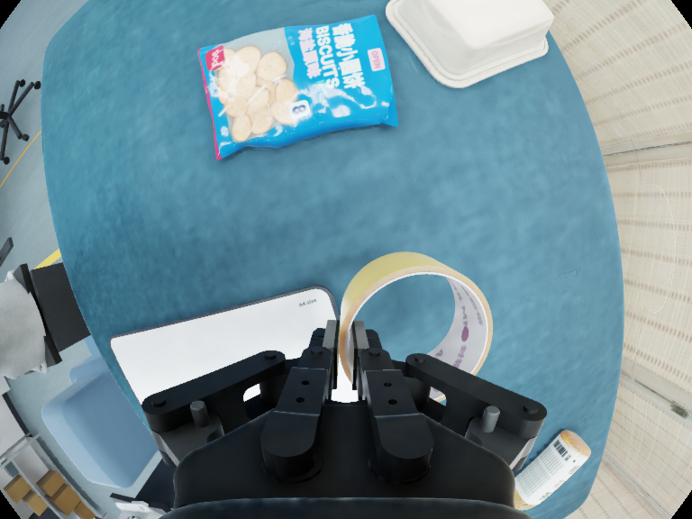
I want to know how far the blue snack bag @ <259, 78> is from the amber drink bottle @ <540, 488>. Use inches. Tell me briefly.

approx 23.3in

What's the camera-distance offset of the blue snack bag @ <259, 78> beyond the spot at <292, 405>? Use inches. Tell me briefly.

Around 5.0in deeper.

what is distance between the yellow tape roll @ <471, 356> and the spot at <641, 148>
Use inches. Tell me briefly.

25.7in or so.

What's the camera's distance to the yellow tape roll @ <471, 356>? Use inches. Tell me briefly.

Close to 6.0in.

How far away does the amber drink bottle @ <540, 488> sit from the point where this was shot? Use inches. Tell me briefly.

Depth: 9.7in.

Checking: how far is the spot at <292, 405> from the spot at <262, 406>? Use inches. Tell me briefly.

Around 1.6in.

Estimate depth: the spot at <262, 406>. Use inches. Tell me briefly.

Roughly 3.9in from the viewpoint.

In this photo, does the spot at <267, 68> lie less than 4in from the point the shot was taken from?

no

